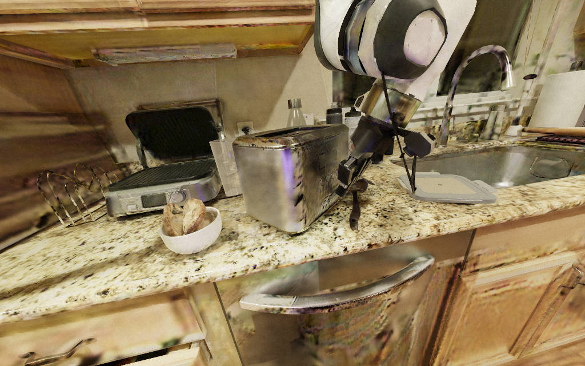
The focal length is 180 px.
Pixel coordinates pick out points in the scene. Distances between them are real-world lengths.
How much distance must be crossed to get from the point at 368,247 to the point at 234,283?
27.4cm

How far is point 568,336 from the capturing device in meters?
0.742

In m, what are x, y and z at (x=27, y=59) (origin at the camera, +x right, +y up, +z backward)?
(-0.830, 0.387, -0.556)

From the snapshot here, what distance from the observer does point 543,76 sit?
3.282 ft

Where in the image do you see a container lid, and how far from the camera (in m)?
(424, 192), 0.470 m

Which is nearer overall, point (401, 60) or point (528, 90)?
point (401, 60)

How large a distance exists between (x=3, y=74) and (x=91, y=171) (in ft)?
1.092

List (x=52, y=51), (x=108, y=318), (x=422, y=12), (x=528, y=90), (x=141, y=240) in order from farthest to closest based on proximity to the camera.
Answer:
(x=528, y=90) > (x=52, y=51) > (x=141, y=240) > (x=108, y=318) > (x=422, y=12)

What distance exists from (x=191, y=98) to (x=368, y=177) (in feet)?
2.609

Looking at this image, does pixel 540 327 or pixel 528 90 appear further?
pixel 528 90

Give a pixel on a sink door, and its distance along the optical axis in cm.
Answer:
(493,318), 59.1 cm

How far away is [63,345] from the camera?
334mm

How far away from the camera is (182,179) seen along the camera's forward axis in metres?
0.518

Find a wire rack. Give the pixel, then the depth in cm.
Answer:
(90,170), 56.3 cm

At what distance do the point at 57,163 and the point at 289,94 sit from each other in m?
0.854

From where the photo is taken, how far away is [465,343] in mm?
623

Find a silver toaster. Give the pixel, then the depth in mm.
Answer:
[291, 159], 303 mm

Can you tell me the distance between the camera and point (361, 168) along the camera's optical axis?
0.365m

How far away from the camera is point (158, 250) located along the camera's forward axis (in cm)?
36.8

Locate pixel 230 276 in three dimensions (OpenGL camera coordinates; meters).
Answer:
(-0.109, -0.164, -0.312)

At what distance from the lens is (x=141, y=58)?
2.053 ft
